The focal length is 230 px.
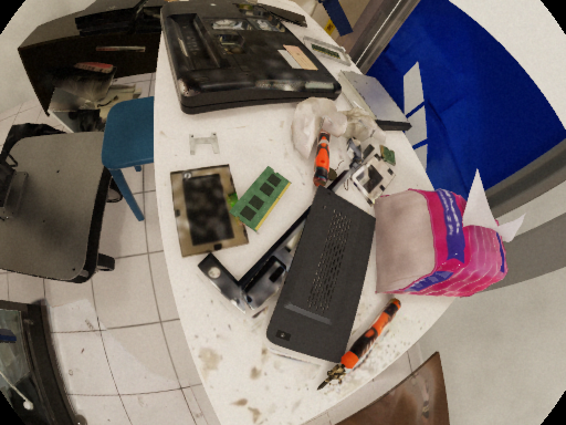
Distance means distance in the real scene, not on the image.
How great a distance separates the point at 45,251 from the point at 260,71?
0.748 meters

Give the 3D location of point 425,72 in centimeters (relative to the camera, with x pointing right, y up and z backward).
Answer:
(26.0, 25.6, -31.0)

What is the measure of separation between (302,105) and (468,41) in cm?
32.3

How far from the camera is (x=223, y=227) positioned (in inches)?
7.36

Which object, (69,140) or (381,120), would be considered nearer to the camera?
(381,120)

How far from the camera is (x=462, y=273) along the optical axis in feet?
0.549

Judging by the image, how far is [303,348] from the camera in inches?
6.41

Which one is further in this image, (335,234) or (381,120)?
(381,120)

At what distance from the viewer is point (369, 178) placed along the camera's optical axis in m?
0.266

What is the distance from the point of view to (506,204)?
22.7cm

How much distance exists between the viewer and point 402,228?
0.201 metres

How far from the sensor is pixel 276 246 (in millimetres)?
193

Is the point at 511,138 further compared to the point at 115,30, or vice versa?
the point at 115,30

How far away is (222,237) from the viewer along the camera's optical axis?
18.3 cm

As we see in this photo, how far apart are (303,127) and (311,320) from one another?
186 mm

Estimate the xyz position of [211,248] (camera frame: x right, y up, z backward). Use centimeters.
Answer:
(-5.7, -2.9, -17.7)

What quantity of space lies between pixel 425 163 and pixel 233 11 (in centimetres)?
45.2
